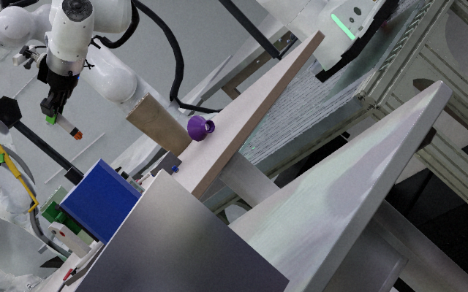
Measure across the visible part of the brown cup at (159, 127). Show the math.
Actual span ≈ 7.6 cm
Edge pixels: (150, 138), (171, 115)
Span in pixels = √((171 - 150)² + (138 - 115)²) = 31 px
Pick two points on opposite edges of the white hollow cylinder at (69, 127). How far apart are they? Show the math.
Actual span ≈ 6.0 cm
Edge pixels: (57, 117), (76, 133)
Span in pixels = √((76 - 57)² + (133 - 117)²) = 25 px
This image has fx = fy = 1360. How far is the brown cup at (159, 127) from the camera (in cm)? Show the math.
Depth = focal length · actual span / span in pixels = 1360 · 7.6 / 31 = 333.4 cm
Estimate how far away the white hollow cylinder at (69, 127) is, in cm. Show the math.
Depth = focal length · actual span / span in pixels = 1360 · 6.0 / 25 = 326.4 cm
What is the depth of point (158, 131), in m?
3.34
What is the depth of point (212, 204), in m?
3.75
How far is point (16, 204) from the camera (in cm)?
473.2
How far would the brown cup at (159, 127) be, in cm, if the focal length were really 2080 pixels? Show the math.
Depth = focal length · actual span / span in pixels = 2080 · 7.6 / 31 = 509.9 cm
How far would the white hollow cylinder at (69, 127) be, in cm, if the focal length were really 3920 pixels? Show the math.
Depth = focal length · actual span / span in pixels = 3920 · 6.0 / 25 = 940.8 cm
